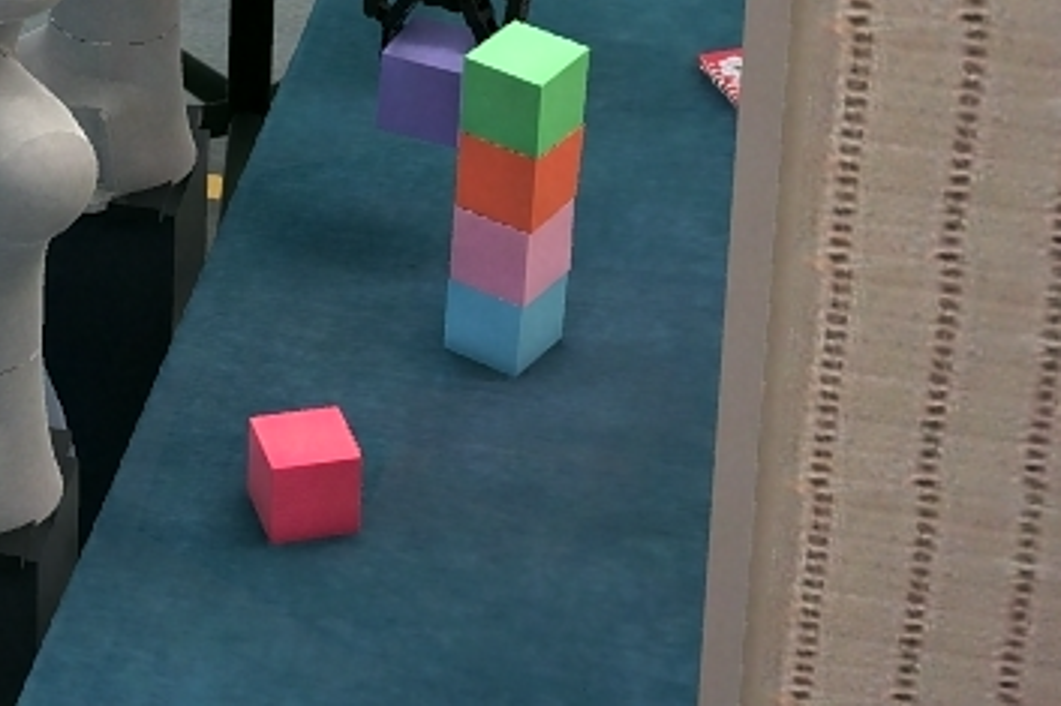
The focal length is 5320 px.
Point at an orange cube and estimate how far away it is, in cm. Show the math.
Position in the image: (512, 193)
Edges: (457, 173), (576, 181)
Apparent size = √((576 - 457)² + (181 - 173)²) = 119 px
Actual size ≈ 9.6 cm
Distance from the camera = focal length · actual size / apparent size = 5320 · 9.6 / 119 = 429.2 cm
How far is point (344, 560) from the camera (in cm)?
404.1
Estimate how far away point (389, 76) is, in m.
4.297
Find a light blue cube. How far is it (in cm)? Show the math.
Position in the image: (494, 337)
Edges: (445, 324), (561, 324)
Apparent size = 561 - 445 = 116 px
Actual size ≈ 9.4 cm
Distance from the camera = focal length · actual size / apparent size = 5320 · 9.4 / 116 = 431.1 cm
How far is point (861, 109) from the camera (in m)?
3.172
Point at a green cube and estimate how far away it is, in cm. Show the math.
Position in the image: (518, 91)
Edges: (462, 67), (582, 110)
Apparent size = √((582 - 462)² + (110 - 67)²) = 127 px
Actual size ≈ 10.6 cm
Distance from the camera = focal length · actual size / apparent size = 5320 · 10.6 / 127 = 444.0 cm
